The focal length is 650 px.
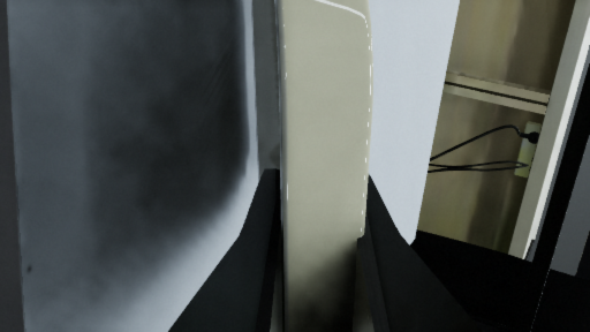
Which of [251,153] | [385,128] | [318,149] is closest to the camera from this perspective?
[318,149]

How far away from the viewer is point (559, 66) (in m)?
1.666

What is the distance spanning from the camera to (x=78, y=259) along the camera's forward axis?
0.684 feet

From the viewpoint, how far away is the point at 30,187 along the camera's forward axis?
7.18 inches

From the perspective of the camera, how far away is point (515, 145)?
1824 millimetres

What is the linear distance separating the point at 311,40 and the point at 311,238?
4.0 centimetres

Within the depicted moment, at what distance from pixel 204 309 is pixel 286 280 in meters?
0.019

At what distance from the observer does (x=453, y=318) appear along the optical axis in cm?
12.0

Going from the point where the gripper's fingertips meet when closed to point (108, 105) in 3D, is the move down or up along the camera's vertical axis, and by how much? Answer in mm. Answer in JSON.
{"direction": "up", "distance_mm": 30}

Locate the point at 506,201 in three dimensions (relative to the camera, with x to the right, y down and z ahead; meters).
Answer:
(0.607, 0.101, 1.876)

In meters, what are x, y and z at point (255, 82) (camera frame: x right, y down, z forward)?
(-0.017, -0.035, 0.273)

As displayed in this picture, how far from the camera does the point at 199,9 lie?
233 mm

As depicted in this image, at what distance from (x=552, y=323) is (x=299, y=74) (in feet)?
5.075

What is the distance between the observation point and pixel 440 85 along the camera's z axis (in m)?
0.614

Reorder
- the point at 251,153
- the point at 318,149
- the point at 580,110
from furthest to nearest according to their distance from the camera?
the point at 580,110
the point at 251,153
the point at 318,149

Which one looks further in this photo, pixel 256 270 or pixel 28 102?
pixel 28 102

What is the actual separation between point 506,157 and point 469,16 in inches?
15.96

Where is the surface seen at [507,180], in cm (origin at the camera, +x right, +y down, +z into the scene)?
(60.4, 4.1, 185.9)

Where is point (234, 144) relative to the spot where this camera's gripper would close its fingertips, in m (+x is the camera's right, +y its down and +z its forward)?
(-0.032, -0.020, 0.111)

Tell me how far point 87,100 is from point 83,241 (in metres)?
0.046

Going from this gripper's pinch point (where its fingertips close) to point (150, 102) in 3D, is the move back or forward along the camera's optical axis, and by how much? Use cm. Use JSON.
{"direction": "forward", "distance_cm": 5.0}

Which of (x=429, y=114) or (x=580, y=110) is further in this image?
(x=580, y=110)

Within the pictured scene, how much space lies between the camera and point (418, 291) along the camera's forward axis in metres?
0.126

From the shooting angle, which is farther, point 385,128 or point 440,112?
point 440,112

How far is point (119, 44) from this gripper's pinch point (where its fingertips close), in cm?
8.2

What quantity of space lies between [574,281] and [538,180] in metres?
0.379

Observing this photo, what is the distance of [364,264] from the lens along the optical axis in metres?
0.132
